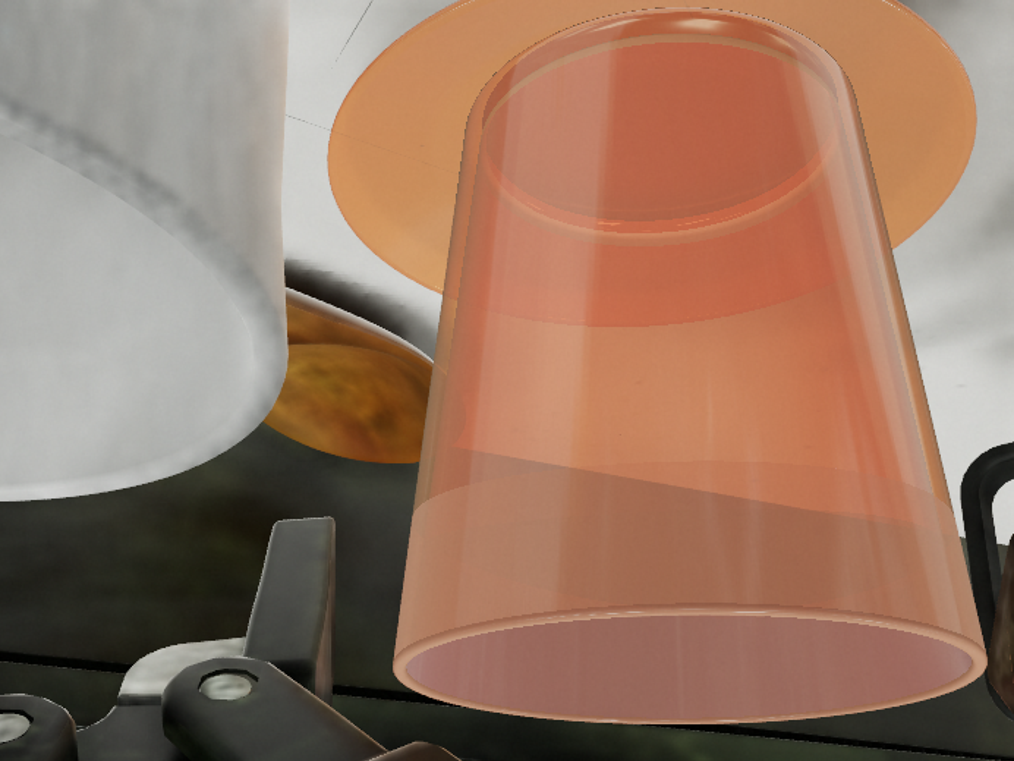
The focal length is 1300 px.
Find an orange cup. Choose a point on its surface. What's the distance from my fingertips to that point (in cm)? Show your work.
Where the fingertips would meet: at (649, 551), depth ~ 17.4 cm
Orange cup: at (680, 540), depth ~ 13.7 cm
Forward = object depth - fingertip depth = 13.7 - 17.4 = -3.7 cm
Right of the fingertips ~ -0.2 cm
Down from the fingertips ~ -0.5 cm
Total distance = sqrt(forward**2 + right**2 + down**2) = sqrt((-3.7)**2 + (-0.2)**2 + (-0.5)**2) = 3.7 cm
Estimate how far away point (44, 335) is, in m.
0.126
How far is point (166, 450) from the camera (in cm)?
11.4
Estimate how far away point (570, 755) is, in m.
0.305
